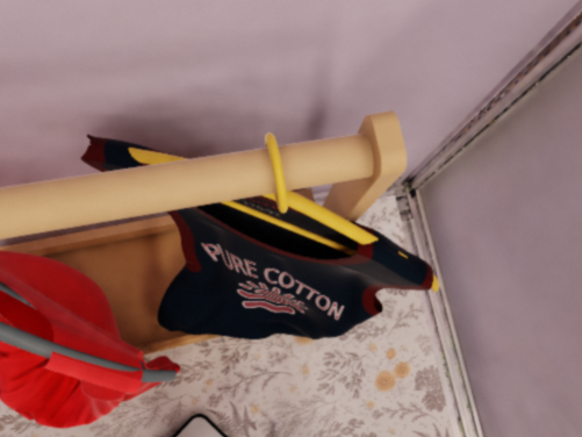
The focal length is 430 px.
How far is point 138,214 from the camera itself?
0.269 meters

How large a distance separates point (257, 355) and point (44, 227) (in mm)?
594

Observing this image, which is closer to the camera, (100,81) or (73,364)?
(73,364)

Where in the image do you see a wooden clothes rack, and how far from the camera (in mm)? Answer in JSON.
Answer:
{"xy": [217, 180], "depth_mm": 263}

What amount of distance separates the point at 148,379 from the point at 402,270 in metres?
0.243

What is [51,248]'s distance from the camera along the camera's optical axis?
780 millimetres

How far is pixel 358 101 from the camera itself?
0.516 metres

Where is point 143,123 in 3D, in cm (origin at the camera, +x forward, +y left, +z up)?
(47.1, 14.8, 9.4)

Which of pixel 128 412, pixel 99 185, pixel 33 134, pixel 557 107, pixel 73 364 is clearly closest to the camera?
pixel 99 185

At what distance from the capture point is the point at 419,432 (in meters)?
0.770

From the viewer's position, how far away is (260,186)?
269 millimetres

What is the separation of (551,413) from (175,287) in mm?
610

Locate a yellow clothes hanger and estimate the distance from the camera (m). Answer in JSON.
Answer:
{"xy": [354, 233], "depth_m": 0.346}

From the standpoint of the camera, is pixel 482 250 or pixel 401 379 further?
pixel 401 379

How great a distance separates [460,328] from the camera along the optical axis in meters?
0.845

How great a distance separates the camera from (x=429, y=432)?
0.771 m

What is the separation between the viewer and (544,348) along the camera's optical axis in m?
0.574

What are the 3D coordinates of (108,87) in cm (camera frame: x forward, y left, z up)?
(39.9, 15.3, 10.9)

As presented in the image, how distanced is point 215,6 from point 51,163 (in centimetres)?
30.0
